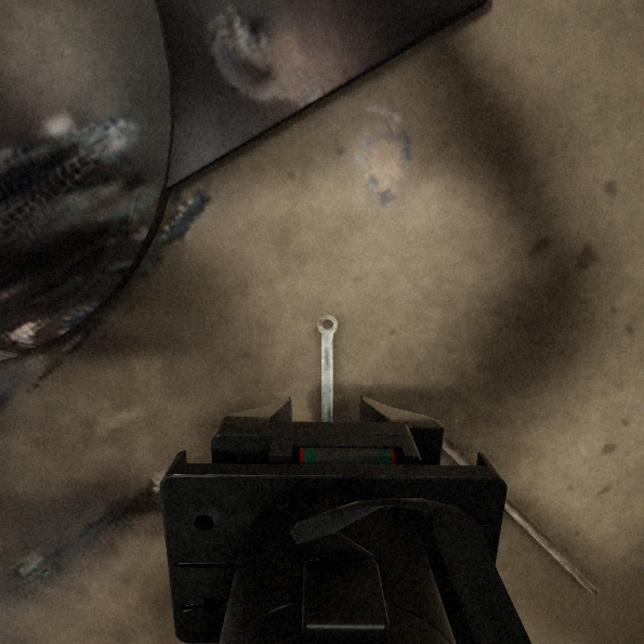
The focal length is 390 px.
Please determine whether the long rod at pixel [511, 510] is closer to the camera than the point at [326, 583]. no
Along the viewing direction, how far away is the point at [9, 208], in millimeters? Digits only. 192
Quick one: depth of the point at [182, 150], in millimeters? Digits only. 202
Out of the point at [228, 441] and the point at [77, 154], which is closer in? point at [228, 441]
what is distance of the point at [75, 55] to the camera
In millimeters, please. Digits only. 177
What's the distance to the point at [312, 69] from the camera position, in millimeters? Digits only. 194
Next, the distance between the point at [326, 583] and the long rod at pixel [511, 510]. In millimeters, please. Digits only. 242
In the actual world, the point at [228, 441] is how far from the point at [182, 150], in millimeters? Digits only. 153
